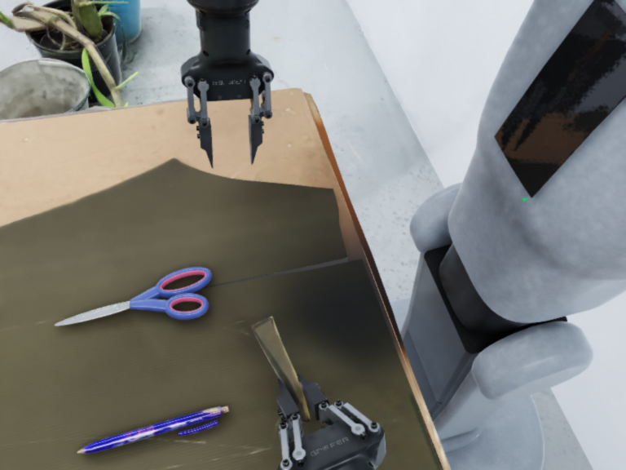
<question>What's the depth of the blue handled scissors seen at (177, 294) in this frame? Tell me briefly.</question>
<answer>Looks like 24.9 in.</answer>
<question>What's the depth of the blue pen seen at (130, 437) in this frame? Tell me briefly.</question>
<answer>Looks like 21.3 in.</answer>
<question>What's the depth of the olive fabric strip seen at (290, 377) in this frame? Tell me briefly.</question>
<answer>Looks like 20.1 in.</answer>
<question>What's the depth of the spot at (542, 459) in this frame? Tell me briefly.</question>
<answer>Looks like 48.9 in.</answer>
<question>What's the depth of the spot at (390, 459) in this frame? Tell me briefly.</question>
<answer>Looks like 22.4 in.</answer>
